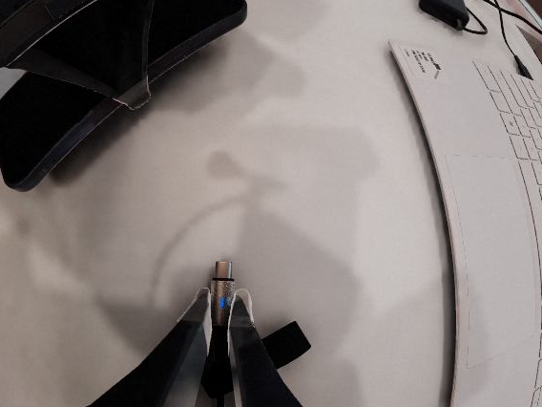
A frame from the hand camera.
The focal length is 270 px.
Between the spot at pixel (232, 294) and the spot at pixel (354, 176), the greater distance from the camera belongs to the spot at pixel (354, 176).
The spot at pixel (423, 323) appears at a camera distance of 10.8 centimeters.
Weighing the spot at pixel (251, 16) against the spot at pixel (115, 144) for camera distance, the nearer is the spot at pixel (115, 144).
The direct distance between the spot at pixel (251, 16) and the spot at pixel (115, 144) works out to 13.2 centimeters.
As for the spot at pixel (313, 28) and the spot at pixel (218, 382), the farther away is the spot at pixel (313, 28).
